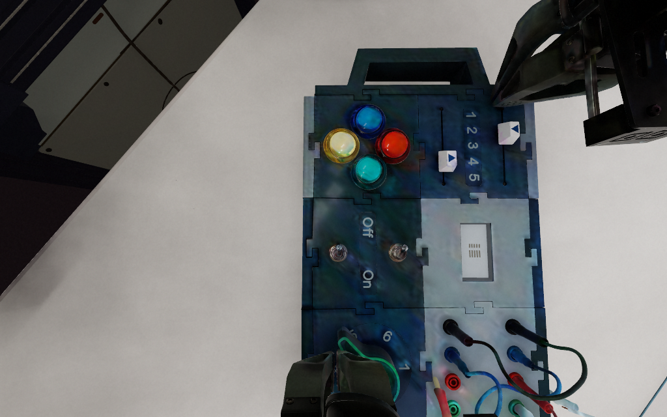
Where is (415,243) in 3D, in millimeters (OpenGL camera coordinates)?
(75, -32, -215)

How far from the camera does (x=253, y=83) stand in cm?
30.7

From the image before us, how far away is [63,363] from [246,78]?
41.7cm

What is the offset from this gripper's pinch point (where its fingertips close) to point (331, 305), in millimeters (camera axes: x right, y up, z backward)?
(-3, 35, -21)

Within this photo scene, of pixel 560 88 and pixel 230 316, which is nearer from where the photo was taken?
pixel 560 88

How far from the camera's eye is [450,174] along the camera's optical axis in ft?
0.721

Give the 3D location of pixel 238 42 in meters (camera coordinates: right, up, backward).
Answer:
(-0.126, 0.222, -0.311)

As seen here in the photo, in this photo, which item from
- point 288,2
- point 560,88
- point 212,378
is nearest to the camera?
point 560,88

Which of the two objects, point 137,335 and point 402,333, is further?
point 137,335

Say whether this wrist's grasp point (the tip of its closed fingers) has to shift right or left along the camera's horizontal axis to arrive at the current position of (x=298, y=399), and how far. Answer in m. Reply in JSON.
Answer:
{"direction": "left", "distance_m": 0.019}

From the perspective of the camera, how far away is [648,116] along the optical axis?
108mm

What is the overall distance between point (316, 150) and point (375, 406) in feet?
0.613

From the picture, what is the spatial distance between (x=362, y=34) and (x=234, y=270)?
0.352 m

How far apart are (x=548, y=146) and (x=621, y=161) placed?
3.83 inches

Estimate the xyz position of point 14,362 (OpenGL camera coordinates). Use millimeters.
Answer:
(-384, -185, -280)

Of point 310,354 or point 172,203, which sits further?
point 172,203

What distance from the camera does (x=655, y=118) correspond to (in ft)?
0.353

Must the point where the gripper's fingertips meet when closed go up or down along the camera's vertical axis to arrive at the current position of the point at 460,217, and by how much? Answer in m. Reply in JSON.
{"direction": "up", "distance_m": 0.115}

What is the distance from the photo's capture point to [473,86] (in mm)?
226

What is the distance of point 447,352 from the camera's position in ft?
0.676

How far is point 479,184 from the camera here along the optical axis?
219mm

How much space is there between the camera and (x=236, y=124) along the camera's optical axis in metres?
0.303

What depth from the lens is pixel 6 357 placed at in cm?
28.1

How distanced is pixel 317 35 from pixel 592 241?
1.466 feet

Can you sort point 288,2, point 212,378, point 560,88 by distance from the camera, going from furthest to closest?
point 288,2 → point 212,378 → point 560,88

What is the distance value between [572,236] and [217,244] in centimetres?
45.2

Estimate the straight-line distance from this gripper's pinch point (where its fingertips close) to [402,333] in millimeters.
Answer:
65
